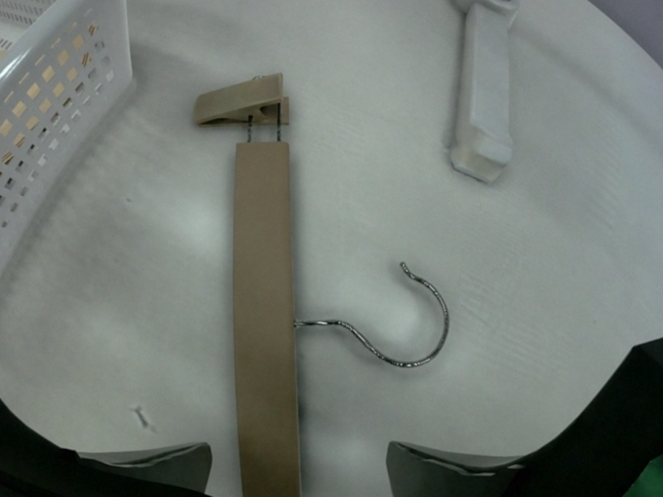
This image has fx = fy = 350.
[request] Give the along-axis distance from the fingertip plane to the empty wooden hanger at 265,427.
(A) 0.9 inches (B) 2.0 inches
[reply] A
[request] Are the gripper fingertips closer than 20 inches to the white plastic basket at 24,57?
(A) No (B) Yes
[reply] B
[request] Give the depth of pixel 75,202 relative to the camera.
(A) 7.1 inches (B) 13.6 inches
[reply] A
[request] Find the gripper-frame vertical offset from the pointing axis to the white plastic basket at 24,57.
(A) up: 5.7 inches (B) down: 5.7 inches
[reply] A
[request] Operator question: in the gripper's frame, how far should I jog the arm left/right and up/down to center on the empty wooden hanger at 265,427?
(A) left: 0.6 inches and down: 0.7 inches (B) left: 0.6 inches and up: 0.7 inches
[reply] A
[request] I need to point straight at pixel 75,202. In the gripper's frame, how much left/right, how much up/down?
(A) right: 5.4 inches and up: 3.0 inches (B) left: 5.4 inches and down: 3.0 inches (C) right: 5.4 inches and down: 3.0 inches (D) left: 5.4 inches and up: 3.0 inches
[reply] D
